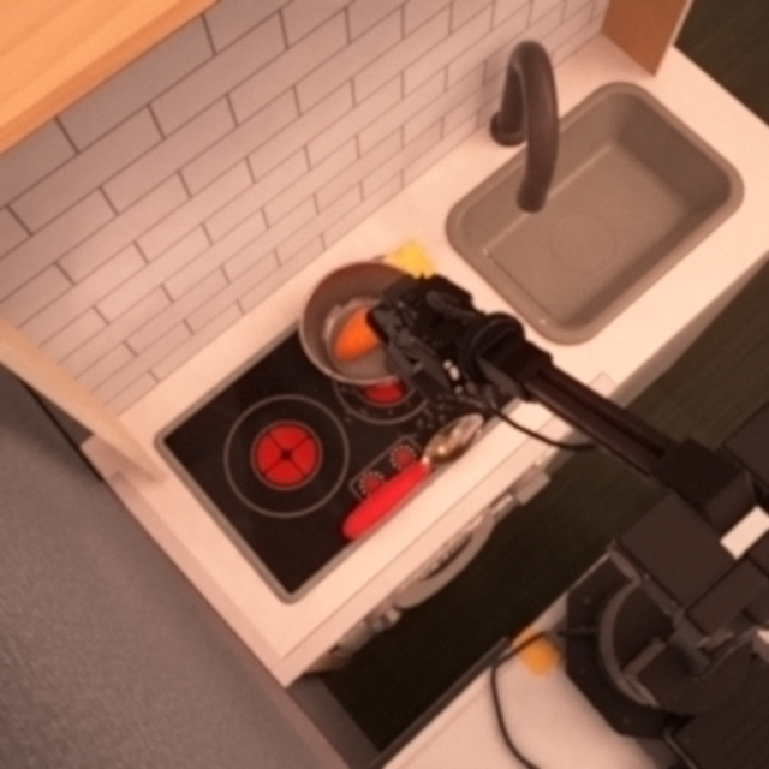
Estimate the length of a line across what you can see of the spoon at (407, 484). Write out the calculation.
Real size ≈ 15.7 cm
Opposite edges: (351, 537), (481, 416)
Apparent size = √((481 − 351)² + (537 − 416)²) = 178 px
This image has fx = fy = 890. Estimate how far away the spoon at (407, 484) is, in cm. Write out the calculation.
Depth = focal length × real size ÷ apparent size = 890 × 15.7 ÷ 178 = 78.5 cm
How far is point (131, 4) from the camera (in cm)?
37.8
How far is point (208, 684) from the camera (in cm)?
56.5
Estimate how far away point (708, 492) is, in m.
0.41
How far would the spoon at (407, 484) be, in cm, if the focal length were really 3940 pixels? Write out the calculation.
Depth = focal length × real size ÷ apparent size = 3940 × 15.7 ÷ 178 = 347.5 cm
